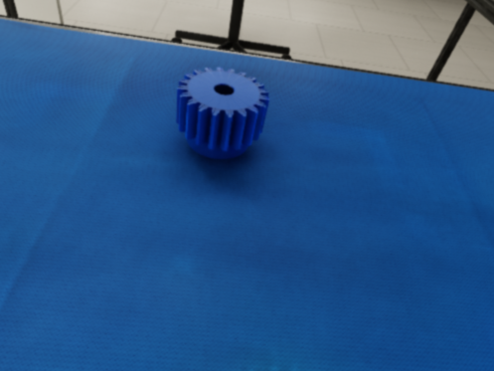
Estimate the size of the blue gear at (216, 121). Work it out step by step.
True size ≈ 7.0 cm
Opposite edges: (208, 156), (229, 68)
Apparent size = √((229 - 208)² + (156 - 68)²) = 90 px
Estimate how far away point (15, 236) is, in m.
0.212
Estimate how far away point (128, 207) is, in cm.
23.8
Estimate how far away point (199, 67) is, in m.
0.380
